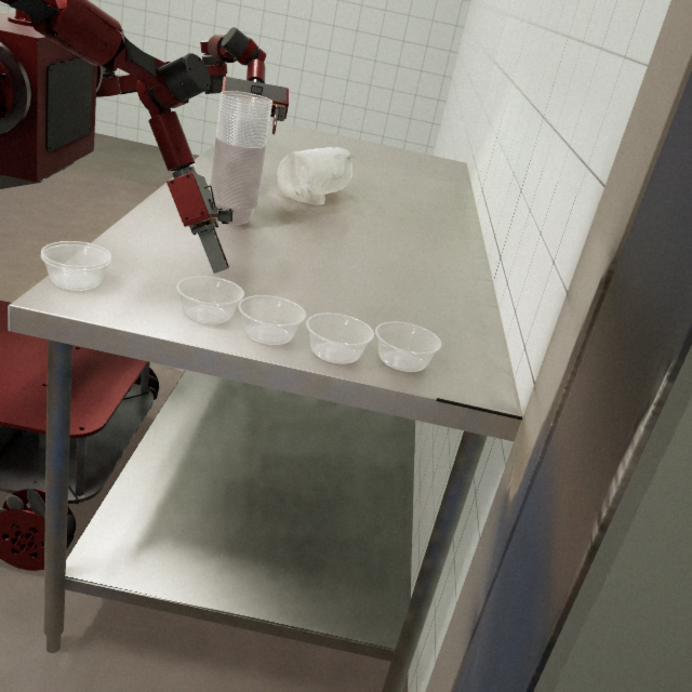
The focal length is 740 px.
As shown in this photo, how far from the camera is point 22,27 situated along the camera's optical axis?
143.3 cm

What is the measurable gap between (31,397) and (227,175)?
0.679 meters

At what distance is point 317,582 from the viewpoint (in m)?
1.544

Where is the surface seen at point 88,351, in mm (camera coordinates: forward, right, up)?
(1919, -665, -15)

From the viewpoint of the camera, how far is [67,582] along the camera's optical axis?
1.434 m

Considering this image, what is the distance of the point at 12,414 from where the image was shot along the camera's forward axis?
1.627m

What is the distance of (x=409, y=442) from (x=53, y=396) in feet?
3.586

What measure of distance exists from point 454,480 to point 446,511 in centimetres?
6.5

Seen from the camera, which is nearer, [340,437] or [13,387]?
[13,387]

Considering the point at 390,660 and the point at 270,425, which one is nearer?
the point at 390,660

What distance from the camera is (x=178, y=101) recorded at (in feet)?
3.808

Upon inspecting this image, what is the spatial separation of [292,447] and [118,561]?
584 mm

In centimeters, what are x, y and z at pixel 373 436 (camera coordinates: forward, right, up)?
(207.2, 7.7, -25.2)

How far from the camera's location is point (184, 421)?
1962mm

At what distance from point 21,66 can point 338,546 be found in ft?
3.782

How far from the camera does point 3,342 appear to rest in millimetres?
1883

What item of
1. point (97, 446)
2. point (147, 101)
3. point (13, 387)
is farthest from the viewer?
point (97, 446)

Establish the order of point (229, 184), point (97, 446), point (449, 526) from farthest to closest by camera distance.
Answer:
point (97, 446) > point (229, 184) > point (449, 526)

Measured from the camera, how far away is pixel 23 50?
1.369m

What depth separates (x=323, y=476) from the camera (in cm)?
186.7

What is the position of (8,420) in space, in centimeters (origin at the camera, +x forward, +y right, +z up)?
(160.7, -73.0, -16.0)

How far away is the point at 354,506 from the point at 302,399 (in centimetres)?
47.3

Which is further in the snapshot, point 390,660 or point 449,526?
point 390,660
